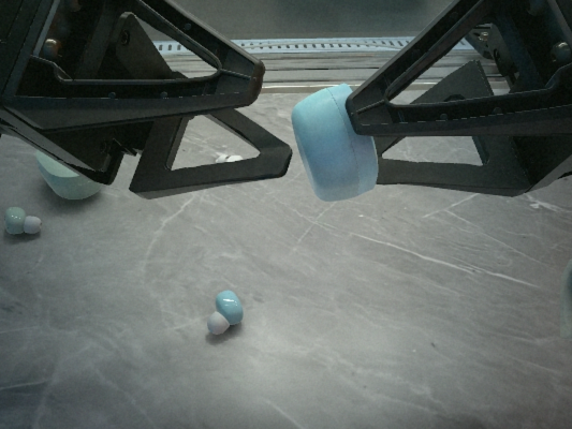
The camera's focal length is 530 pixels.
Estimate the distance from the camera to the blue earbud at (229,314). A rough figure will do. Answer in a sentence. The camera is separated from the blue earbud at (229,314) by 30 cm.
Range to the light blue charging case at (335,150)? A rough figure will do. Answer in a sentence. The z-distance from the camera to the light blue charging case at (335,150) is 20 cm.
what's the real distance the light blue charging case at (335,150) to the blue earbud at (229,314)
A rough figure will do. Answer in a sentence. From the light blue charging case at (335,150) to the blue earbud at (229,314) it is 14 cm.
quick check: the point at (407,10) or the point at (83,75) closer to cam? Answer in a sentence. In the comparison between the point at (407,10) and the point at (83,75), the closer to the camera is the point at (83,75).
which is nearer, the point at (57,335) or the point at (405,74)
Answer in a sentence. Of the point at (57,335) and the point at (405,74), the lower depth value goes to the point at (405,74).
depth of the green earbud at (12,225)
A rough figure will do. Answer in a sentence. Measured from the camera, the green earbud at (12,225) is 36 cm away.
camera to the point at (2,101) distance pls
A rough figure will do. Answer in a sentence. The point at (2,101) appears at a camera distance of 17 cm.
